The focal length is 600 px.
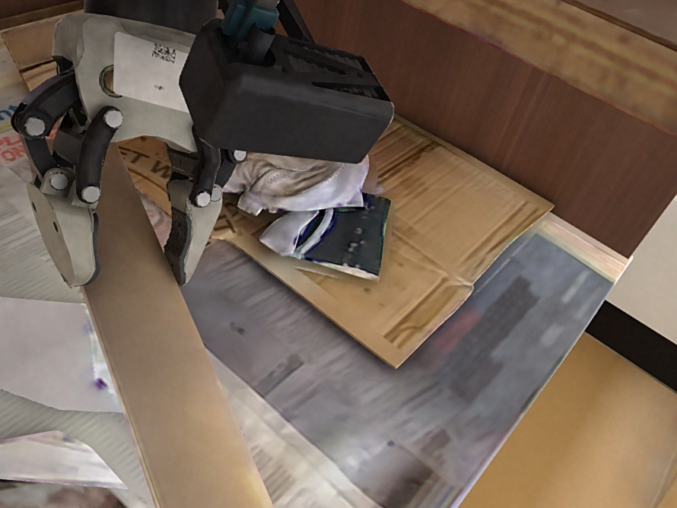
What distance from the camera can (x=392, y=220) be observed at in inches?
19.33

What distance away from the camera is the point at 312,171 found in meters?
0.487

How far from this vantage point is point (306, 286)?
43.0cm

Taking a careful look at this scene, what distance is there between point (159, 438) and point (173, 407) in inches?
0.60

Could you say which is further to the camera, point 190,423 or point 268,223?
point 268,223

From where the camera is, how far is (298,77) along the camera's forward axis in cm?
18.9

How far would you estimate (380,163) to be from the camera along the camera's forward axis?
0.547m

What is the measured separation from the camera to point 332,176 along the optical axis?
47.1 cm

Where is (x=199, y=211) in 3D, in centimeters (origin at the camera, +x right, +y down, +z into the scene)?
(-7.0, -2.2, 29.9)

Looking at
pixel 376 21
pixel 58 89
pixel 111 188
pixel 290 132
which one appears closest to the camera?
pixel 290 132

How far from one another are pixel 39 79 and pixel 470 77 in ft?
1.262

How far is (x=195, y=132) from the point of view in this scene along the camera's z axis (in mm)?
274

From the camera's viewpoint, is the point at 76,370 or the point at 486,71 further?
the point at 486,71

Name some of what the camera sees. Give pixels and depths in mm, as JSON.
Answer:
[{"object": "flat brown strip", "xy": [203, 438], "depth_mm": 259}]

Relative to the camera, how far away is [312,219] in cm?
46.2

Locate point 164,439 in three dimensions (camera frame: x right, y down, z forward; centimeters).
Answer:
(-7.4, 7.9, 25.2)

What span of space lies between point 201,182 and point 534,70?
33.6 cm

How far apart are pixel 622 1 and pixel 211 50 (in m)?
0.204
